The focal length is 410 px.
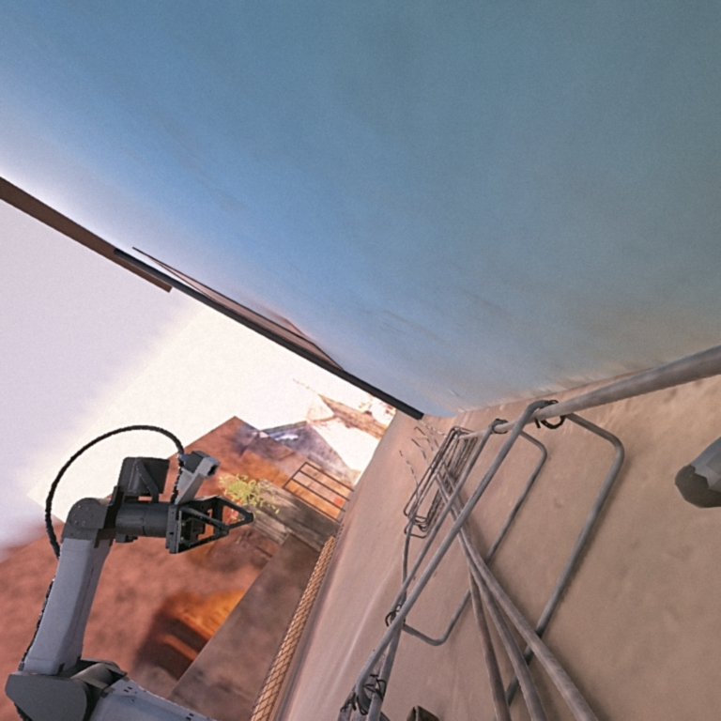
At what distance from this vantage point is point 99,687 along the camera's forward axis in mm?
589

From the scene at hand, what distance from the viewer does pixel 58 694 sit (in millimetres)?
576

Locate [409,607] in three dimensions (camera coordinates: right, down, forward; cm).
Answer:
(3.5, 17.3, 28.9)

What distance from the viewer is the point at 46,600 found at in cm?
65.0

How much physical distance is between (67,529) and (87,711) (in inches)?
9.90

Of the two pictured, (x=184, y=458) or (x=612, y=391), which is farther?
(x=184, y=458)

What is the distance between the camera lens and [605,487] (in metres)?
0.289

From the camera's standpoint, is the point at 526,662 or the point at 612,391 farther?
the point at 526,662

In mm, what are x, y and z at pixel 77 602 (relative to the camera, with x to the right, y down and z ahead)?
(-436, 372, 636)

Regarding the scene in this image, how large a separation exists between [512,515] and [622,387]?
0.329 m

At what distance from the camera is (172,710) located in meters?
0.602

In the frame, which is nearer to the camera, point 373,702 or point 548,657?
point 548,657

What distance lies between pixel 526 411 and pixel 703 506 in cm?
23.1

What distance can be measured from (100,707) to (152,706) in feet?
0.223

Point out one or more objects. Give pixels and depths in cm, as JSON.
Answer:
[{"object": "stirrup", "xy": [478, 450], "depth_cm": 46.6}, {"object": "loose bar", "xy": [536, 707], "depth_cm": 22.3}, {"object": "grey steel rebar cage", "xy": [637, 382], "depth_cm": 14.8}]

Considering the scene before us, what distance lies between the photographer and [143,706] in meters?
0.592

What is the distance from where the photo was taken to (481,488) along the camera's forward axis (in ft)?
0.959

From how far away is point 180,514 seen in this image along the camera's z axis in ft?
2.036
